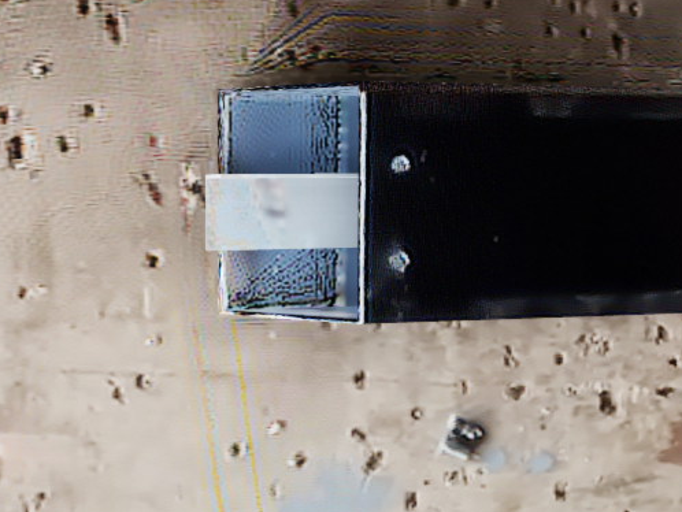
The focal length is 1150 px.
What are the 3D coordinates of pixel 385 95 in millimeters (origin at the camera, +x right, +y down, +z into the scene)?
(9, -34, 244)

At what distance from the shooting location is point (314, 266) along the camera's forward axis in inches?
10.59

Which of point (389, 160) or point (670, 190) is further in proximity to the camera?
point (670, 190)

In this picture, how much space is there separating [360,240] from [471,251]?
1.00 inches

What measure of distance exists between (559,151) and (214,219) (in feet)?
0.26

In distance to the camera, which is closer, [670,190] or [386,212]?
[386,212]

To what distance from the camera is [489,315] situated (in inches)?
10.00

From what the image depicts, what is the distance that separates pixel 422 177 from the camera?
0.25 metres

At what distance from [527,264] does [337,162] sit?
0.165 ft

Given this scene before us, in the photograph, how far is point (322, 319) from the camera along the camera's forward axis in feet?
0.82

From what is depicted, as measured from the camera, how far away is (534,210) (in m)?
0.26

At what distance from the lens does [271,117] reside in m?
0.26

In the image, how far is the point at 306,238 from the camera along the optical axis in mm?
265

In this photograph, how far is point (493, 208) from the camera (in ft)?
0.83

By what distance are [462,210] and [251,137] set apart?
0.168 feet

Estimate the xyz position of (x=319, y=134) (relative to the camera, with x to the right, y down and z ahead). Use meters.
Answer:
(-0.005, -0.028, 0.268)
